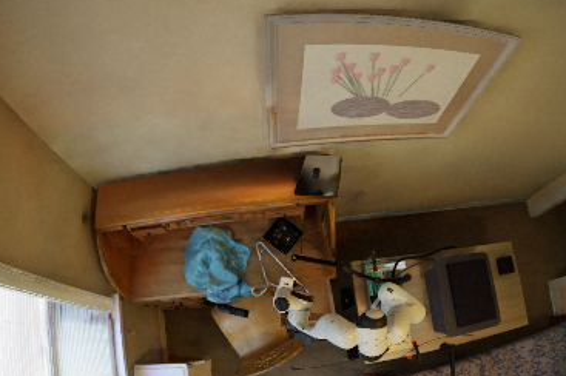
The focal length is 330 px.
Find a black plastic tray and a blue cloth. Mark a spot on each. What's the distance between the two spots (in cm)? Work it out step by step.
Black plastic tray: at (272, 230), depth: about 191.3 cm
Blue cloth: at (213, 262), depth: about 177.9 cm
Offset across the image: about 36.5 cm
Depth offset = 191.3 - 177.9 = 13.4 cm
Straight-line distance = sqrt(offset across the image^2 + depth offset^2) = sqrt(36.5^2 + 13.4^2) = 38.9 cm
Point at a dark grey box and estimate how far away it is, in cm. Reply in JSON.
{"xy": [461, 281], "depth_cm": 170.8}
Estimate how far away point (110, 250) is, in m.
1.541
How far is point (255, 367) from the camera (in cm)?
173.7
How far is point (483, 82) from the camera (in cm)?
119.8
